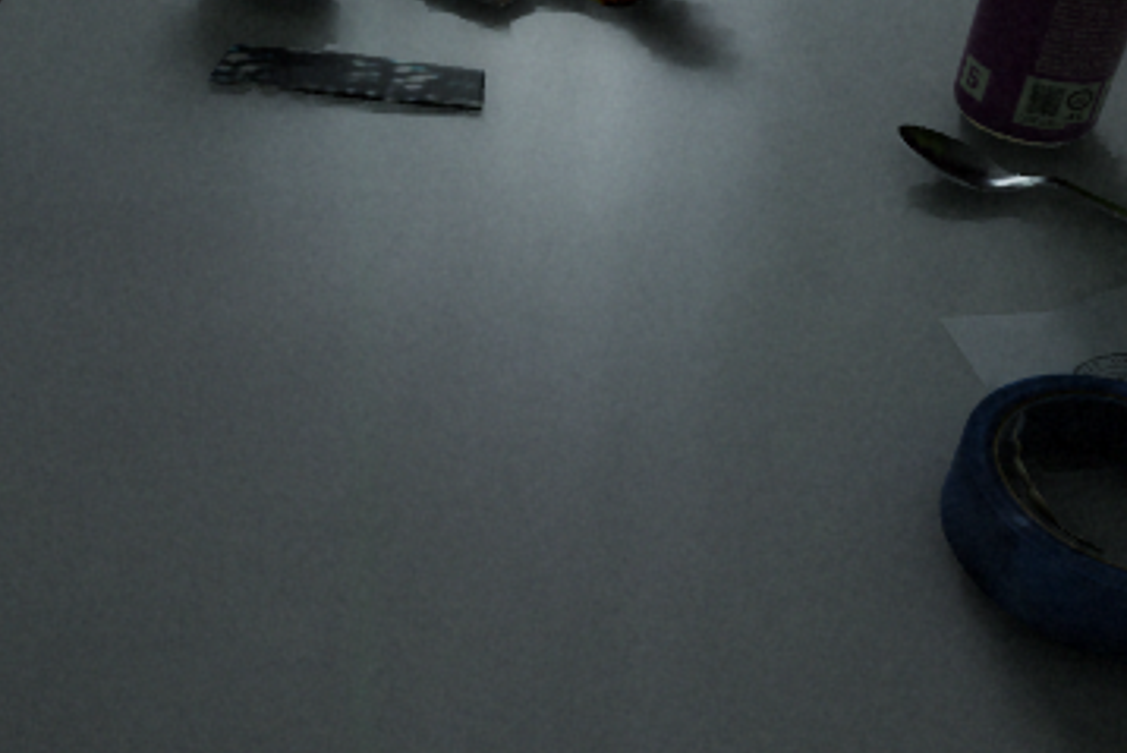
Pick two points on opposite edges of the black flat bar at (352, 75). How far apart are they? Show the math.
Real span ≈ 10.9 cm
Edge pixels: (220, 61), (484, 90)
Span in the image = √((484 - 220)² + (90 - 61)²) = 266 px
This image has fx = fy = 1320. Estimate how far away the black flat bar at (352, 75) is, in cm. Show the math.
Depth = focal length · real span / span in the image = 1320 · 10.9 / 266 = 54.1 cm
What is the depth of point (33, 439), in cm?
36.8
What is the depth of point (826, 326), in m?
0.457
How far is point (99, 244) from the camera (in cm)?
44.1
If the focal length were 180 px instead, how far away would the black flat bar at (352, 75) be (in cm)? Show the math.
Depth = focal length · real span / span in the image = 180 · 10.9 / 266 = 7.4 cm
